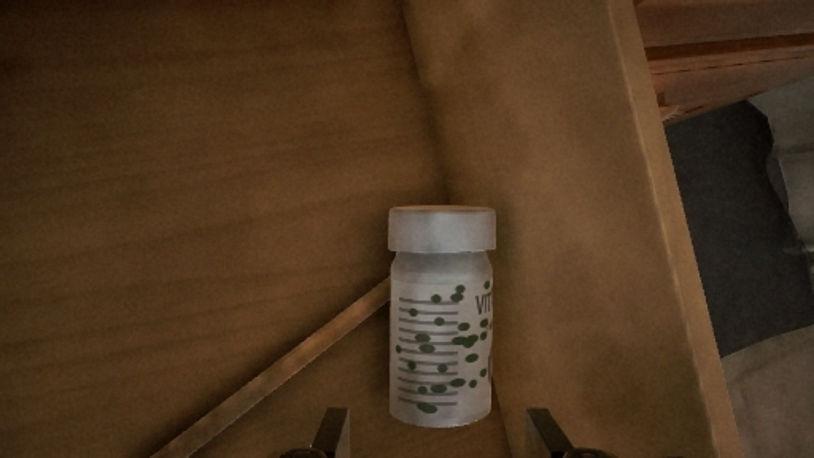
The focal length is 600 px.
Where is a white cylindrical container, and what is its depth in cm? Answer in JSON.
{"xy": [445, 320], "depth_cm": 21.1}
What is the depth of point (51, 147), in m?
0.199
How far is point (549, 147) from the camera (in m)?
0.202
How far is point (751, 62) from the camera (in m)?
0.506
